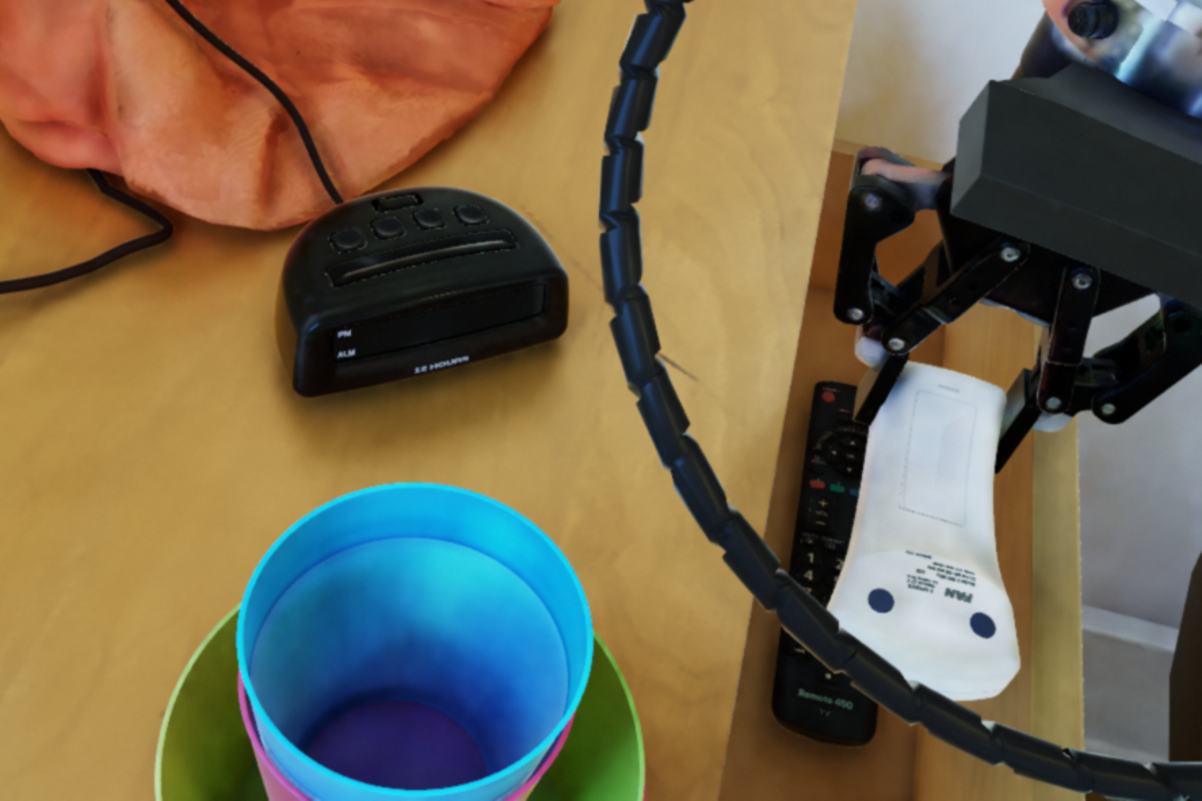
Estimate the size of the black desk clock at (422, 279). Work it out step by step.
True size ≈ 9.8 cm
Opposite edges: (275, 312), (552, 250)
Apparent size = √((552 - 275)² + (312 - 250)²) = 284 px
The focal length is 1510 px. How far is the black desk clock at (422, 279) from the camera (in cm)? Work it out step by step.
Depth = focal length · true size / apparent size = 1510 · 9.8 / 284 = 52.1 cm
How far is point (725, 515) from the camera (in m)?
0.354
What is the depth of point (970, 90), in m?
0.923
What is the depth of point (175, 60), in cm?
54.8
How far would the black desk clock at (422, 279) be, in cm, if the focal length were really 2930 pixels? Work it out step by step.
Depth = focal length · true size / apparent size = 2930 · 9.8 / 284 = 101.1 cm
